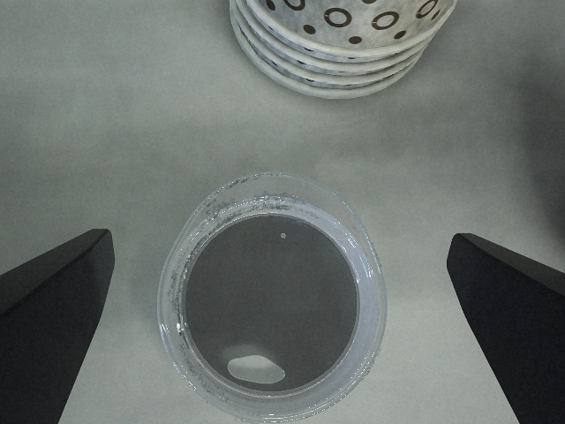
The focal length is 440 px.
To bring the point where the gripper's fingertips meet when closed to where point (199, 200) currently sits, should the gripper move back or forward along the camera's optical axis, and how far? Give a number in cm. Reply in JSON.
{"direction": "forward", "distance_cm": 6.0}

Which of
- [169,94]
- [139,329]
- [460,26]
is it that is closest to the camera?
[139,329]

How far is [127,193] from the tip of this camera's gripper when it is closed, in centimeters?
8.6

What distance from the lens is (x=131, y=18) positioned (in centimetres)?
19.1

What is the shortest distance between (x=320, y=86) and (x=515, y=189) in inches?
3.61

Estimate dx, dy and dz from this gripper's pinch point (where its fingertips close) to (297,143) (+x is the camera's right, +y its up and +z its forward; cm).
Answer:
(0.6, 3.8, 7.0)

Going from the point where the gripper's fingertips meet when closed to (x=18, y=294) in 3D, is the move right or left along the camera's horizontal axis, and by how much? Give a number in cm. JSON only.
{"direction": "left", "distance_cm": 4.4}

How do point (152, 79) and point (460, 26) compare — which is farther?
point (460, 26)

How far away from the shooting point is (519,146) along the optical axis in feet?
0.63

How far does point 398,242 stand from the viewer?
0.581 ft

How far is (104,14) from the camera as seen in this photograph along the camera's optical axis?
0.625 feet

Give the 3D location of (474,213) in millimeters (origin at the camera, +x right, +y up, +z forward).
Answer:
(78, -1, 183)

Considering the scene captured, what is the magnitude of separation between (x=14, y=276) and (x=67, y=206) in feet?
0.32

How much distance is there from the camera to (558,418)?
8.2 cm

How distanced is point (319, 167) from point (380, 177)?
26mm

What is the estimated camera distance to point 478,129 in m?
0.19

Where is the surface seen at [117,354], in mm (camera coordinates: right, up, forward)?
(-59, -51, 157)

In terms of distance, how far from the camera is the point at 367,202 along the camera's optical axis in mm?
180

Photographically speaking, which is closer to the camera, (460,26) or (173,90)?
(173,90)

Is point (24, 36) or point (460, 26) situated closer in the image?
point (24, 36)

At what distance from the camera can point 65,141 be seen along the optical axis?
175 millimetres

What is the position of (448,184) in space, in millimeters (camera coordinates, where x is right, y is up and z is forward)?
(68, 11, 185)

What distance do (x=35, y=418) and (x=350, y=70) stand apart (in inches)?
5.69

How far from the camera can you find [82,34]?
0.19m

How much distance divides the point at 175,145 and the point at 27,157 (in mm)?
58

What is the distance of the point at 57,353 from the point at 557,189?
0.635 ft

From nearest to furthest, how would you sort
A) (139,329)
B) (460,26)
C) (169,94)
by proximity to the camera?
(139,329)
(169,94)
(460,26)
